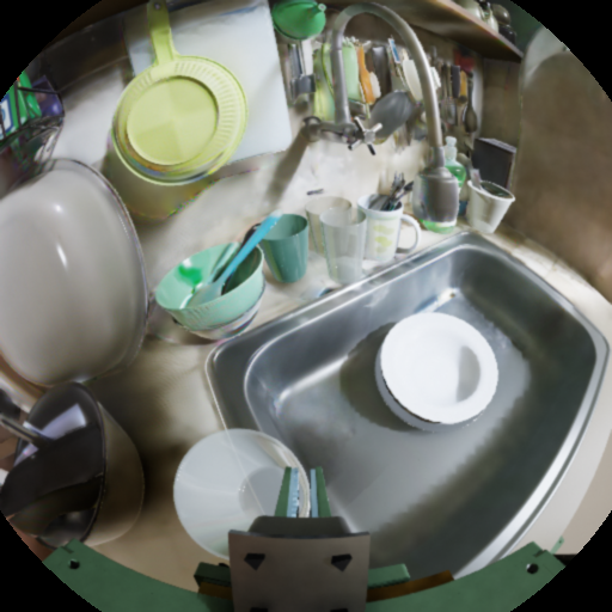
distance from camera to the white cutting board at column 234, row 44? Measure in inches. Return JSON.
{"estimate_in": 7.6}
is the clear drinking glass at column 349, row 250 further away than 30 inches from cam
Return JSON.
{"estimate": false}
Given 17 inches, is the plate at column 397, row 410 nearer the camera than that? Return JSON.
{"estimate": true}
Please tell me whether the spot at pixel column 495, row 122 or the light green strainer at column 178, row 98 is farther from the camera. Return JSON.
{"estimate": "spot at pixel column 495, row 122"}
